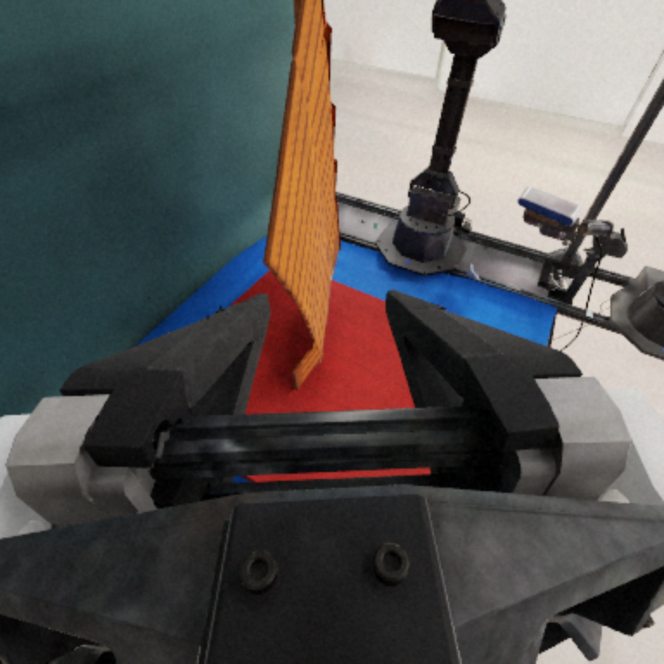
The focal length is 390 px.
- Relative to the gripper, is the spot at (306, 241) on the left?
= yes
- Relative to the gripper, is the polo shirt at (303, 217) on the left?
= yes
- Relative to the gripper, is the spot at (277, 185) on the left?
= yes
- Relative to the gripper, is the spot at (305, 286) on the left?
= yes
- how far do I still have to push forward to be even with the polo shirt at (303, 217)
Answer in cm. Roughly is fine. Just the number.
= 21
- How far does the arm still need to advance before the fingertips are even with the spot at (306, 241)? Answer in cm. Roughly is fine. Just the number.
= 21
